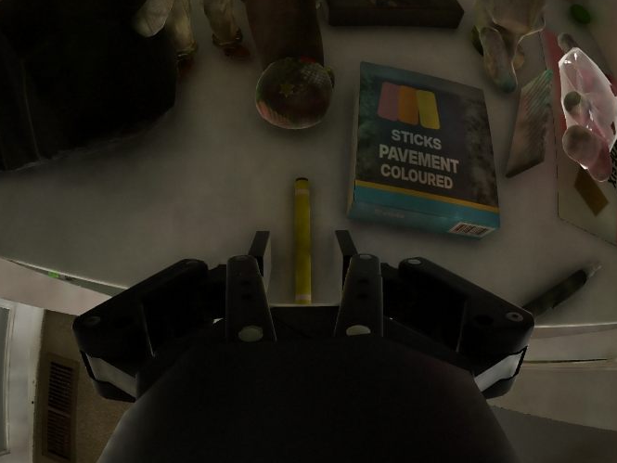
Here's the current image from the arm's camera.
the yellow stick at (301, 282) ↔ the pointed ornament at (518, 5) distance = 24.7 cm
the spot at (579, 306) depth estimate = 18.3 cm
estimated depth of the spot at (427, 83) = 19.4 cm
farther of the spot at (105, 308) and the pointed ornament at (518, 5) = The pointed ornament at (518, 5)
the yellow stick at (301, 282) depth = 17.8 cm
